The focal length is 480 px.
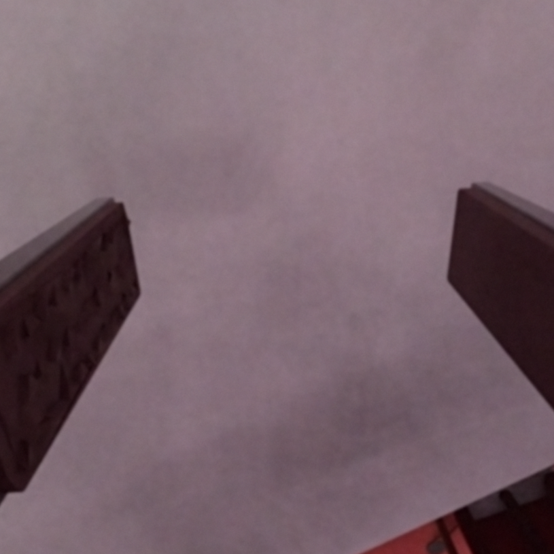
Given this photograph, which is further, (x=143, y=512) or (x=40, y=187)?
(x=143, y=512)

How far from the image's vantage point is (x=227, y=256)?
6.40 inches

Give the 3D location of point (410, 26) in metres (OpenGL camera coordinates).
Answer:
(0.039, 0.072, -0.146)

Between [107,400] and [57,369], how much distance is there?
123 millimetres

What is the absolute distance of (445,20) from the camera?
0.477 feet

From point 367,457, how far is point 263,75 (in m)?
0.139

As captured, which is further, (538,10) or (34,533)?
(34,533)

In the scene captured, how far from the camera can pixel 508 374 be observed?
0.172m

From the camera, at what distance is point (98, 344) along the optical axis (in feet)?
0.243

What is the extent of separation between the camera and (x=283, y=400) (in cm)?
17.5

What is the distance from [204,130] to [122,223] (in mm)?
71

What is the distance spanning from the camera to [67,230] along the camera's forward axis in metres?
0.075

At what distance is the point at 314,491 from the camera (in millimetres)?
185

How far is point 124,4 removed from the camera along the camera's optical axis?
0.477ft

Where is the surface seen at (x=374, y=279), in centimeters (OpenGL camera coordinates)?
(3.3, -0.2, -16.4)

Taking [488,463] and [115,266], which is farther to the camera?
[488,463]

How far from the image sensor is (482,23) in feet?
0.478

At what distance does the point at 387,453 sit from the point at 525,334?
0.129 m

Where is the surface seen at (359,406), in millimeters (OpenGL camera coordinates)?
(31, -49, -176)

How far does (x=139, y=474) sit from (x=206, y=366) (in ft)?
0.177

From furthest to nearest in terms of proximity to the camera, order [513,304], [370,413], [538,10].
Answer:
[370,413] → [538,10] → [513,304]

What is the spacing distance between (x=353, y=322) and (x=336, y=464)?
0.059 m

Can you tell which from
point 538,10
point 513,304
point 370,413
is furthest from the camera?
point 370,413
